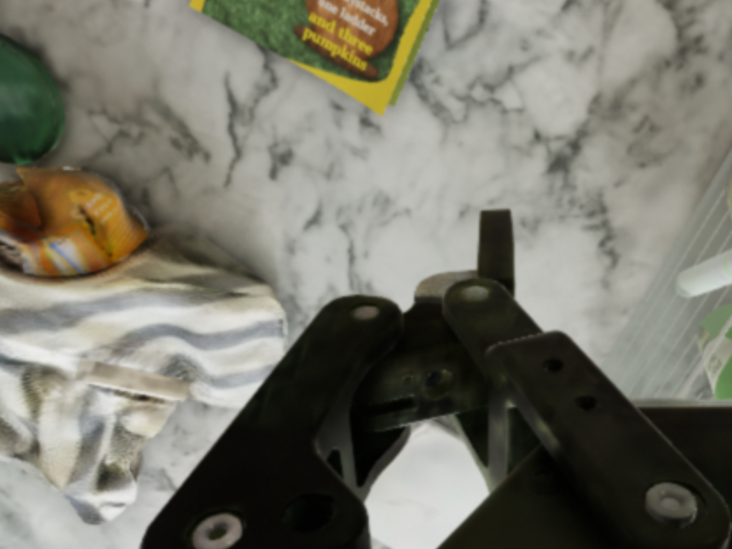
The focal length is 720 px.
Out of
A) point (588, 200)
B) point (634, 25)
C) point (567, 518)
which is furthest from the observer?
point (588, 200)

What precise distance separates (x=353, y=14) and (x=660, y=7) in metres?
0.173

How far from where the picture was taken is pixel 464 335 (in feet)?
0.373

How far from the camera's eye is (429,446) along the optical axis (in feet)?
1.866

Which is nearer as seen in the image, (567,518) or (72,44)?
(567,518)

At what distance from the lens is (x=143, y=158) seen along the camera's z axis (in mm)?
512

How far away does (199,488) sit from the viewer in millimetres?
88

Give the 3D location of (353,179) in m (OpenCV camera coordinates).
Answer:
(-0.007, -0.062, 0.484)

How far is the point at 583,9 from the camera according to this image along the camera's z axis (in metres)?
0.398

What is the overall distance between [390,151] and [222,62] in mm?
115

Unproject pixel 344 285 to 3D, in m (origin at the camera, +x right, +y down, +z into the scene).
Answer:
(-0.013, 0.008, 0.526)

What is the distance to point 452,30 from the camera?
422 millimetres

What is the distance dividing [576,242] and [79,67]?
13.19 inches

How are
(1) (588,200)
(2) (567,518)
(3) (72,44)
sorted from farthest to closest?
(3) (72,44) > (1) (588,200) > (2) (567,518)

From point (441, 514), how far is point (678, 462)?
21.77 inches

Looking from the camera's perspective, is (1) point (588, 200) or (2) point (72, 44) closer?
(1) point (588, 200)

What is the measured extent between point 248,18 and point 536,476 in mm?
400

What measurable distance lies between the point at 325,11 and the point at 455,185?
13.1cm

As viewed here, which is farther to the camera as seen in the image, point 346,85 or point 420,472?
point 420,472

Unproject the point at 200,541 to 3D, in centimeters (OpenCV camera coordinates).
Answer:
(-1.7, 2.8, 8.1)

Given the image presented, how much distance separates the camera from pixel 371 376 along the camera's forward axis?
12.0cm

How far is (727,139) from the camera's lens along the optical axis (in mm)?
412

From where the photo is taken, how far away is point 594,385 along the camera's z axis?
3.54 inches
